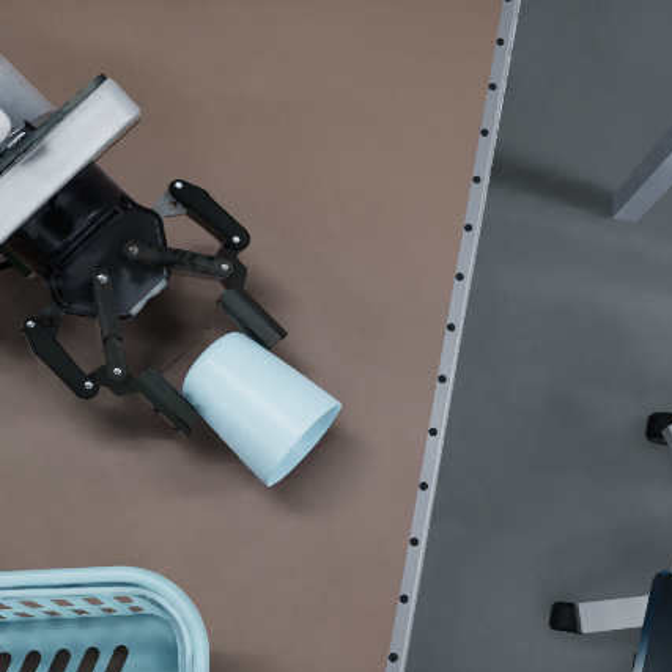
To grasp the blue cup, the gripper must open about 62 millimetres.
Relative to the camera, the blue basket sits at a depth of 666 millimetres.
